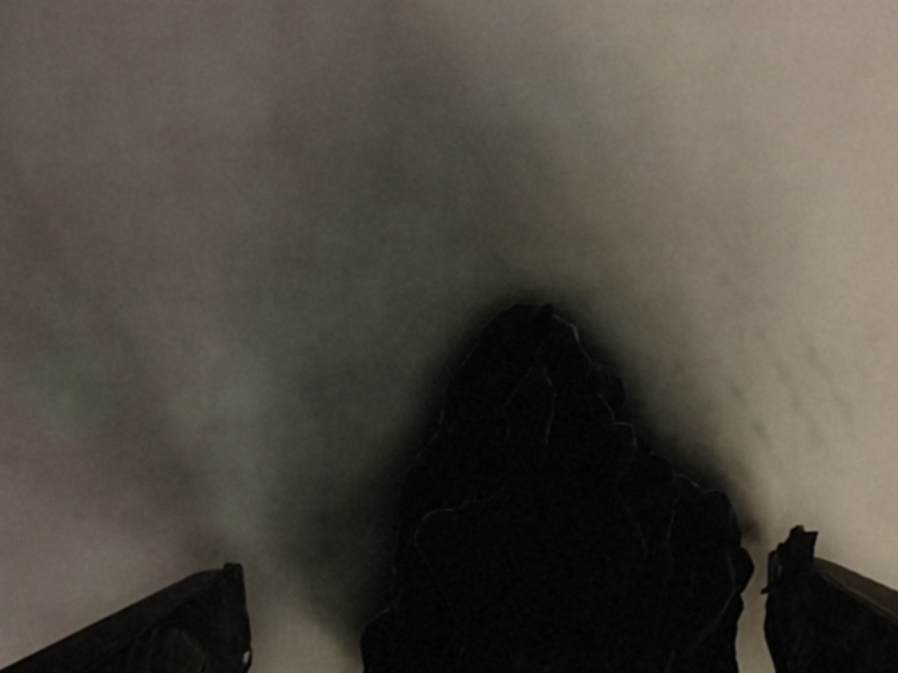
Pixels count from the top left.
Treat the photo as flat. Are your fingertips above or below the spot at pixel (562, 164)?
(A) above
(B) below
B
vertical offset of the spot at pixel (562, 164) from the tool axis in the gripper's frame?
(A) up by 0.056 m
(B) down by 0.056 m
A
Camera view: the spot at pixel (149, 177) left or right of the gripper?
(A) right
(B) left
B
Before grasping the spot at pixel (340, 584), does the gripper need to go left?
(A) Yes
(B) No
A
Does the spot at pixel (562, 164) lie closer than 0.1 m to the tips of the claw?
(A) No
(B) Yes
B
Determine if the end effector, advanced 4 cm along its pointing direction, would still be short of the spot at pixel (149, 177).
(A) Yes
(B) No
B
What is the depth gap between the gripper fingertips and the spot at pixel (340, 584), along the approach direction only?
0.010 m
